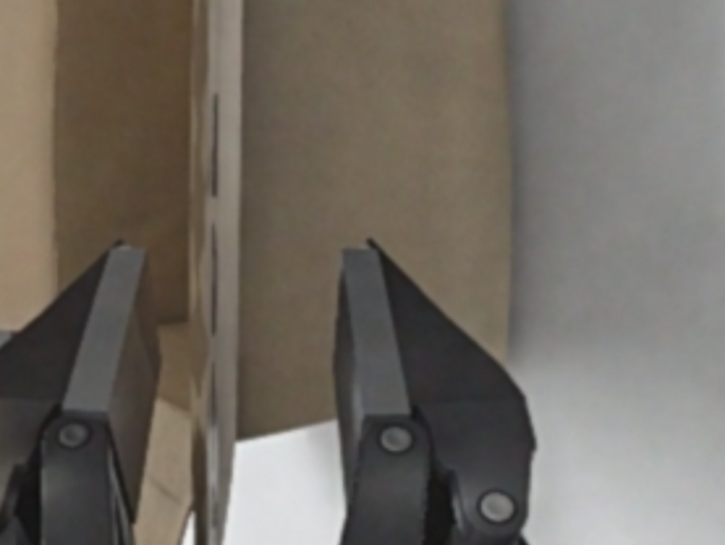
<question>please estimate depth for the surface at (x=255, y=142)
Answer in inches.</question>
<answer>6.0 inches from the camera.</answer>
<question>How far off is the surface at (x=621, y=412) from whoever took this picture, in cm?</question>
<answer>The camera is 19.4 centimetres from the surface at (x=621, y=412).</answer>
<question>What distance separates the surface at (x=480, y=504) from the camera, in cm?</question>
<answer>7.7 centimetres from the camera.</answer>
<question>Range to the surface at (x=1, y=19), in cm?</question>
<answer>It's roughly 24.5 centimetres from the lens.</answer>
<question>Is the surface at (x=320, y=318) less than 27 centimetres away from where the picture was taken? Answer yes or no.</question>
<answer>yes</answer>
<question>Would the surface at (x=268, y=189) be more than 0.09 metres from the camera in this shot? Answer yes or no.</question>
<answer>yes</answer>
